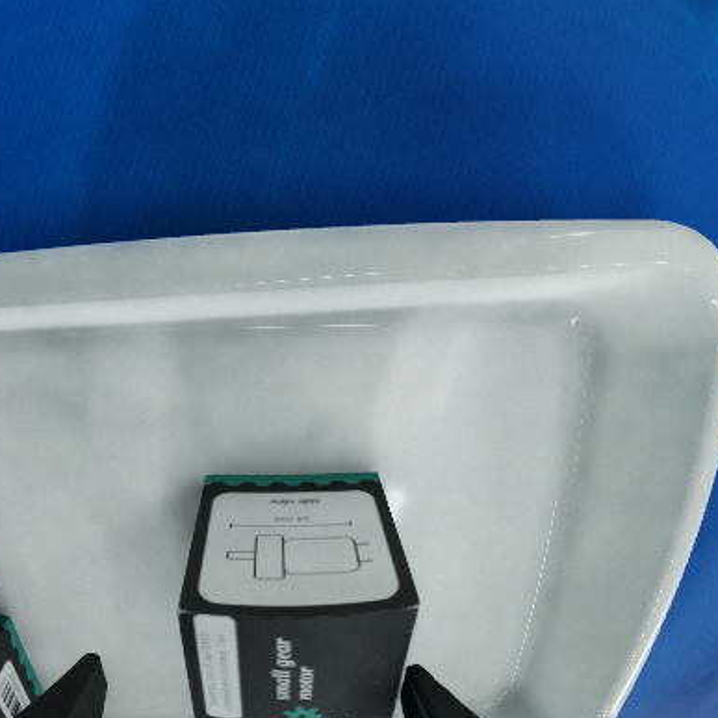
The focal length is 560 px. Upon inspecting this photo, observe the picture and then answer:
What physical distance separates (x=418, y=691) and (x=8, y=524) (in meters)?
0.128

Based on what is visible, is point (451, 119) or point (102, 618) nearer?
point (451, 119)

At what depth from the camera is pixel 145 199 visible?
125 mm

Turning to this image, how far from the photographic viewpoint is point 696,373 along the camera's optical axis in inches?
4.79

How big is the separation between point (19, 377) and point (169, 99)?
0.084 metres

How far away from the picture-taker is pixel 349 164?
130 millimetres

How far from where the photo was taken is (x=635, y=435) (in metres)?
0.141

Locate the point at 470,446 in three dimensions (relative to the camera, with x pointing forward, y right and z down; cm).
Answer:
(15.6, 3.2, 2.5)

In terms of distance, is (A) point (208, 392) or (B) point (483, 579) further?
(B) point (483, 579)

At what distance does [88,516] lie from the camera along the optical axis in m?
0.147

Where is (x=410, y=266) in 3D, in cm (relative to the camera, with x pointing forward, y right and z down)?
(9.6, 0.9, -1.6)

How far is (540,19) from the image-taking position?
12.4 cm

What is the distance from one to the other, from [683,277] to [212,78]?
117 millimetres

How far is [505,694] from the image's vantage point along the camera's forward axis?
0.200 m

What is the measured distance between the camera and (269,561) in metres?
0.114

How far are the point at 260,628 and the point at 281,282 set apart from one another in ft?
0.214

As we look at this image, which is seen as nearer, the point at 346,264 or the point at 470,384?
the point at 346,264
